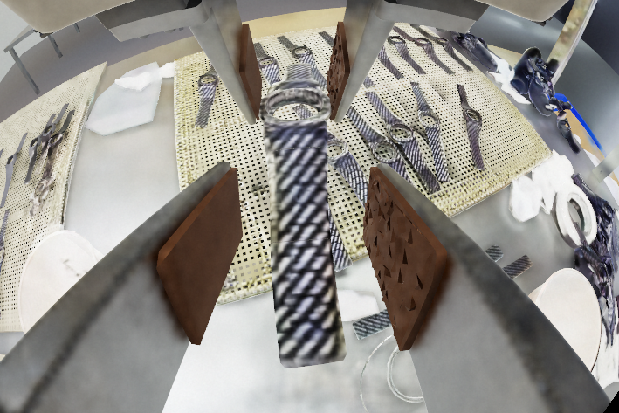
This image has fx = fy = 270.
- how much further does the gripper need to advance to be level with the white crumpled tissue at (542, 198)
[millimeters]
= 200
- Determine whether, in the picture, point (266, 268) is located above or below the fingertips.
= below
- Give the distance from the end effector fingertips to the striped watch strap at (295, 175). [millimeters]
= 17
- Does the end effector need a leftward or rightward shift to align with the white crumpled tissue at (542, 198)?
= right
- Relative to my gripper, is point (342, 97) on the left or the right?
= right
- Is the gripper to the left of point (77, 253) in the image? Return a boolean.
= false
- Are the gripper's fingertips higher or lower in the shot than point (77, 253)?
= higher
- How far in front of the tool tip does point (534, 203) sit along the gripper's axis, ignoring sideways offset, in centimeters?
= 19.3
